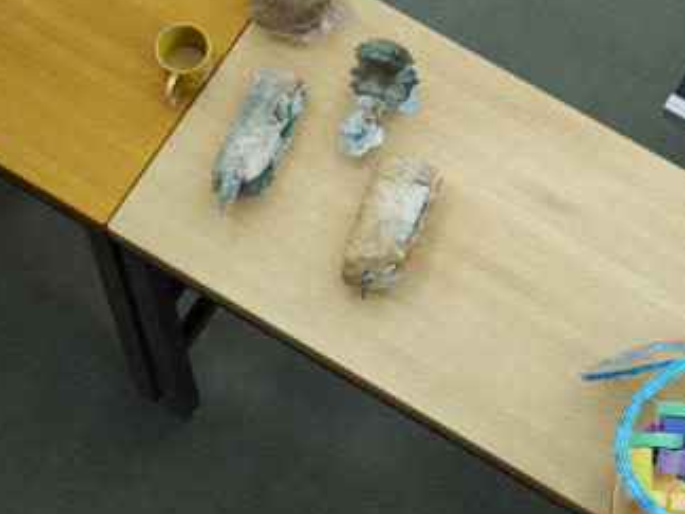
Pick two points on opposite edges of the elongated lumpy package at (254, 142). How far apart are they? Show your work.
Real size ≈ 9.6 cm
Opposite edges: (228, 131), (280, 154)
Size in the image = √((280 − 228)² + (154 − 131)²) = 57 px
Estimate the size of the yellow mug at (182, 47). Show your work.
Real size ≈ 11.2 cm
Opposite edges: (178, 23), (191, 88)
Size in the image = √((191 − 178)² + (88 − 23)²) = 66 px
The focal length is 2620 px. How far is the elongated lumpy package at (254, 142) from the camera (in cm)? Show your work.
Depth = focal length × real size ÷ size in the image = 2620 × 9.6 ÷ 57 = 441.3 cm
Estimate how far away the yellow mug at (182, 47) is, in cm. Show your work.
Depth = focal length × real size ÷ size in the image = 2620 × 11.2 ÷ 66 = 444.6 cm
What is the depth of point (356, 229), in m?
4.286
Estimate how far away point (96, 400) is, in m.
5.323
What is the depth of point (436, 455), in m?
5.278
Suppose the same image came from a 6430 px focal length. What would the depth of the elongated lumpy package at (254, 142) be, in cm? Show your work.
Depth = focal length × real size ÷ size in the image = 6430 × 9.6 ÷ 57 = 1082.9 cm
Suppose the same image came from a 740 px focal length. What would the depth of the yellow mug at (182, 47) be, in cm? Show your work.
Depth = focal length × real size ÷ size in the image = 740 × 11.2 ÷ 66 = 125.6 cm
